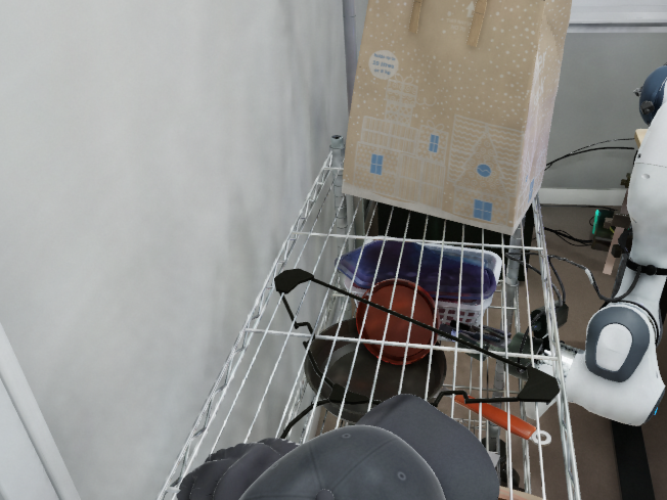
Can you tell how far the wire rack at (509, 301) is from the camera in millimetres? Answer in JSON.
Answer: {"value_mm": 1370}
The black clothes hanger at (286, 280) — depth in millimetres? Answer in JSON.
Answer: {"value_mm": 892}
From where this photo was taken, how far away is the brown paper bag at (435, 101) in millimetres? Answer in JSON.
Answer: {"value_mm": 944}
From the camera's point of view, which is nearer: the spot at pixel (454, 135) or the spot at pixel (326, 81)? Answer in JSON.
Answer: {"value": "spot at pixel (454, 135)"}
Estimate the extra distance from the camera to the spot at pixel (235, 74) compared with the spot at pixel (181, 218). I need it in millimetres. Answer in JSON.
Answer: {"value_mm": 203}
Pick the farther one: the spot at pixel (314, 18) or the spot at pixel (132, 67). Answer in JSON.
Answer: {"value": "spot at pixel (314, 18)"}
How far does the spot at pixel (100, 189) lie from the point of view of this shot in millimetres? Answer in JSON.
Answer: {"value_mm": 672}
